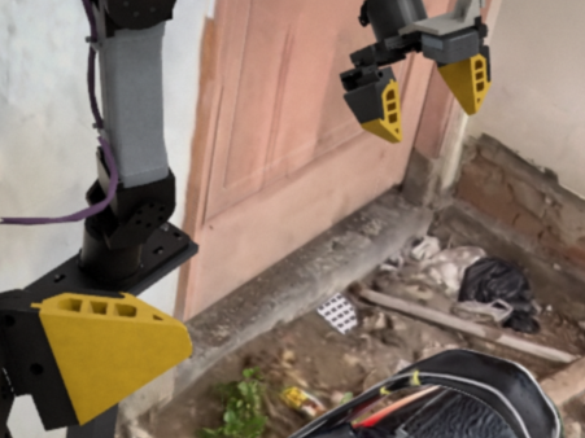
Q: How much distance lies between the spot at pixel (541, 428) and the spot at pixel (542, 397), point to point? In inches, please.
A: 1.3
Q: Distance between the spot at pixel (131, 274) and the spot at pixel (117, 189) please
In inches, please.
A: 5.1
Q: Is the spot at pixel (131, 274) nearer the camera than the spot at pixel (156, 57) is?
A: no
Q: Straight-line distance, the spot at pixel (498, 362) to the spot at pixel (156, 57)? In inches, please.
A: 17.1
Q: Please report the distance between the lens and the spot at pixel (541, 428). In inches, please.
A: 40.8
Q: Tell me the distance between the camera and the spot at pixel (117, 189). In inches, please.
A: 45.0
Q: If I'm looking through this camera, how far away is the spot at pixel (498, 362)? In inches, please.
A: 42.7
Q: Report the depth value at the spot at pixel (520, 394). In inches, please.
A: 41.6
